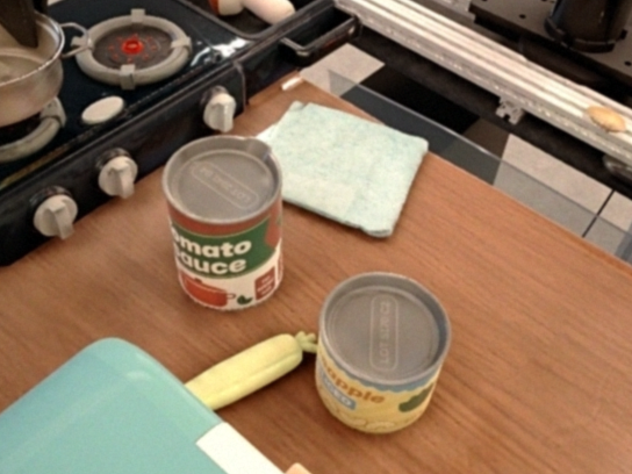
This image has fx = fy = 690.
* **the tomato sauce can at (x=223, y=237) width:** 62 millimetres
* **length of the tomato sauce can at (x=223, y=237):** 104 millimetres
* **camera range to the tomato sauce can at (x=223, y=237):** 365 millimetres
